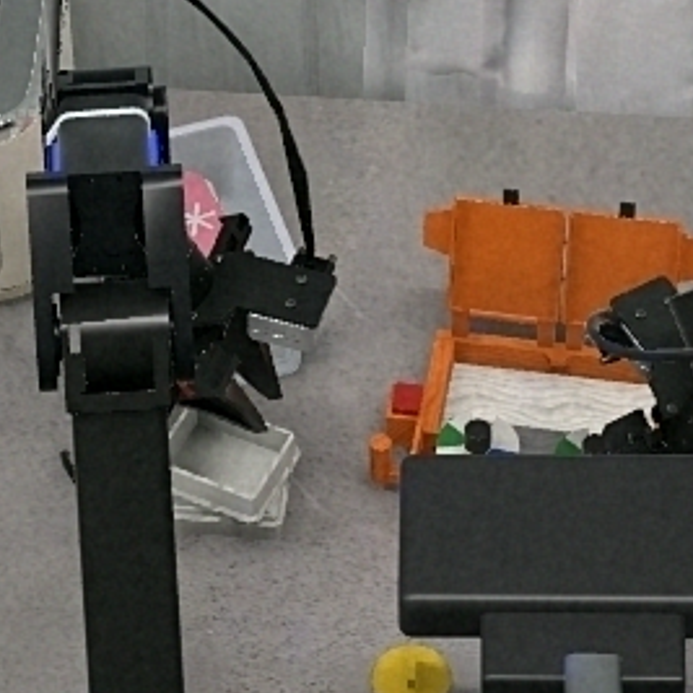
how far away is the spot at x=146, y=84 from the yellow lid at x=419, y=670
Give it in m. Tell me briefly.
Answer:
I'd say 0.41 m.
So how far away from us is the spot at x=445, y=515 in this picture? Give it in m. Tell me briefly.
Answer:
Estimated at 2.56 m.
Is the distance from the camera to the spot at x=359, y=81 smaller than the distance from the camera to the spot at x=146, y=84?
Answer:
No
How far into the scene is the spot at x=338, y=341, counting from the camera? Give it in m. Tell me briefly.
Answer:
That's 3.07 m.
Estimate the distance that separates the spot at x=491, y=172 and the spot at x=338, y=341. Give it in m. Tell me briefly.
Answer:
The distance is about 0.18 m.
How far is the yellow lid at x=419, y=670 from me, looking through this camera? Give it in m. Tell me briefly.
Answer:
I'd say 2.85 m.
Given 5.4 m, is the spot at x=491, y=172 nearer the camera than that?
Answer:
Yes
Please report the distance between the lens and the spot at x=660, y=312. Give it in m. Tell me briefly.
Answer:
Its depth is about 2.79 m.
